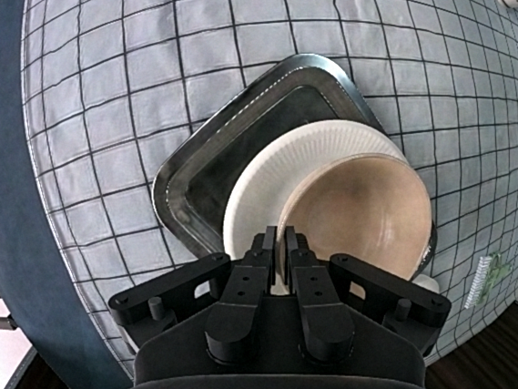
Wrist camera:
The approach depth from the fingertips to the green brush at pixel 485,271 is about 11.5 centimetres.
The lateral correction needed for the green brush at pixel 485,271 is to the right.
